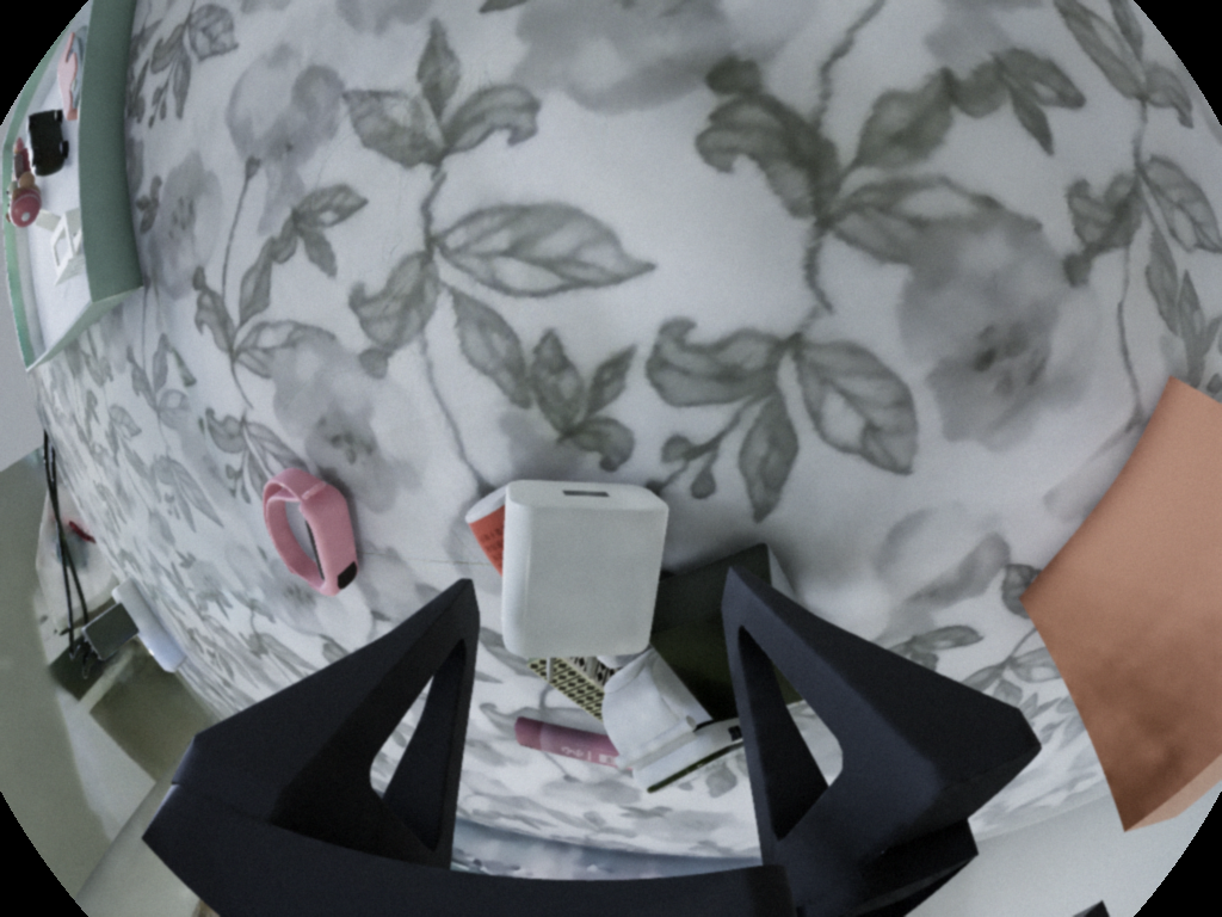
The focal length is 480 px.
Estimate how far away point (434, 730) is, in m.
0.086
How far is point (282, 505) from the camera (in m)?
0.180
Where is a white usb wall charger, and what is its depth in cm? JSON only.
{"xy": [563, 546], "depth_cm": 11.2}
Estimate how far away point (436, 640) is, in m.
0.081
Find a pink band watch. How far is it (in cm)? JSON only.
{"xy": [334, 542], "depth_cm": 16.5}
